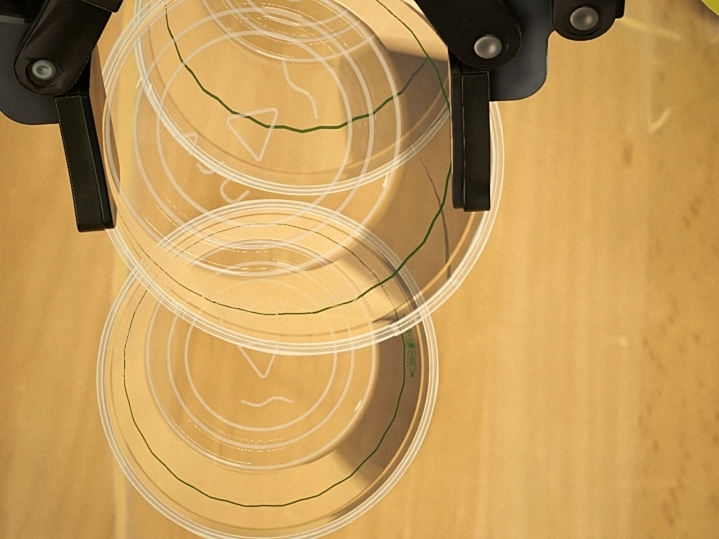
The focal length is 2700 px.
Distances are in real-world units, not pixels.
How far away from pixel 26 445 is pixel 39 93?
0.770 ft

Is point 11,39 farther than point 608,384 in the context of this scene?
No

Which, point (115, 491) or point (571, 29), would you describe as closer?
point (571, 29)

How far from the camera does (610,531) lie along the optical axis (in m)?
0.737

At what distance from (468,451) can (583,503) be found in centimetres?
3.5

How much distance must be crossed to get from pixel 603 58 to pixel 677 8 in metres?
0.025

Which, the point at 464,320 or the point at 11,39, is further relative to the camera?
the point at 464,320

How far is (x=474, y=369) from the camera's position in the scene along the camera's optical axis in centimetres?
74.0

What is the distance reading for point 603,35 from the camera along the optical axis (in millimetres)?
748

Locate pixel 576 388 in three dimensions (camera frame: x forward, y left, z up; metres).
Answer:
(0.740, -0.060, -0.033)

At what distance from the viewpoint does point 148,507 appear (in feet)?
2.412

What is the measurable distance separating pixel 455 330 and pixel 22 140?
130 millimetres

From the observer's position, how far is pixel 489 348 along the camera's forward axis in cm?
74.0

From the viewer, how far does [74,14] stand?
19.89 inches

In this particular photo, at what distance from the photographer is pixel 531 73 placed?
522 millimetres

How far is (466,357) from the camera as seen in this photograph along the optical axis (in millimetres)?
740

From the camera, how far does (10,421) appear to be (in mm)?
736

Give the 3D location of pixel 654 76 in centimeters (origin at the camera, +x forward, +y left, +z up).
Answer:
(74.7, -8.2, 5.4)

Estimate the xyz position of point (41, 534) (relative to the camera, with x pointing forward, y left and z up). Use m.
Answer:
(0.734, 0.086, -0.072)

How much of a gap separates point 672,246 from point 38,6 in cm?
27.4
